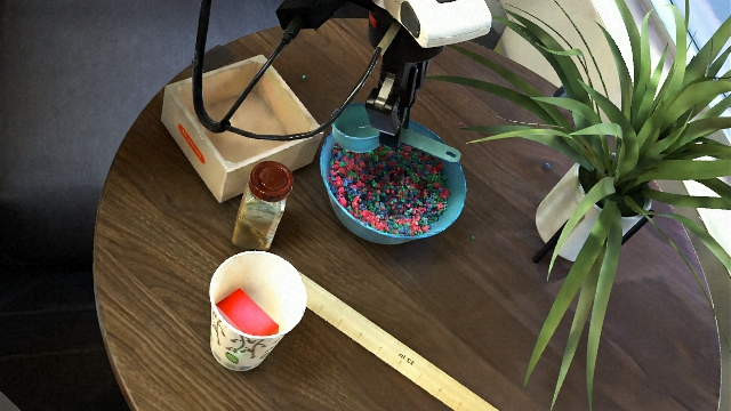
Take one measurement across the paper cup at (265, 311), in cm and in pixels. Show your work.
Real size ≈ 8.3 cm
Edges: (211, 311), (304, 311)
Size in pixels = 304 - 211 = 93 px
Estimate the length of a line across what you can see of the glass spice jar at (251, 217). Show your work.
Real size ≈ 4.5 cm
Edges: (237, 212), (277, 226)
Size in pixels = √((277 - 237)² + (226 - 212)²) = 42 px
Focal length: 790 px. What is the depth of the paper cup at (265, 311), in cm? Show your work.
Distance = focal length × real size / size in pixels = 790 × 8.3 / 93 = 70.5 cm
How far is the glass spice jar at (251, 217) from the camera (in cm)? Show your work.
Distance = focal length × real size / size in pixels = 790 × 4.5 / 42 = 84.6 cm
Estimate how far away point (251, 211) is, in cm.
80.4
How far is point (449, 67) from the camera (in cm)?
111.7
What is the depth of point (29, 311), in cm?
181.2
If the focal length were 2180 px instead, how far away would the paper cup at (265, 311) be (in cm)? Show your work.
Distance = focal length × real size / size in pixels = 2180 × 8.3 / 93 = 194.6 cm
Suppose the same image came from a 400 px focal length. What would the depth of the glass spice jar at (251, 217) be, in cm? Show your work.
Distance = focal length × real size / size in pixels = 400 × 4.5 / 42 = 42.9 cm
